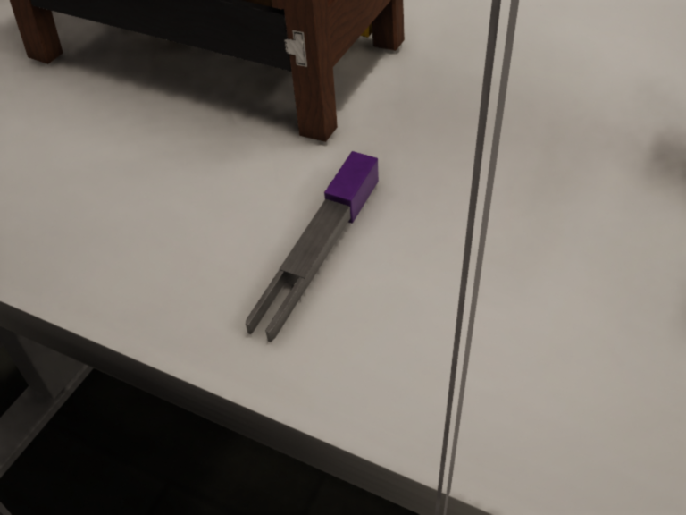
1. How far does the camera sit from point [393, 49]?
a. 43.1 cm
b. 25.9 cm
a
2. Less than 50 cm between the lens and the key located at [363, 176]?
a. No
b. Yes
b
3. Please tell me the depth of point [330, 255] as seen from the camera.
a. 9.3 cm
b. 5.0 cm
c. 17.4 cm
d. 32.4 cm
d
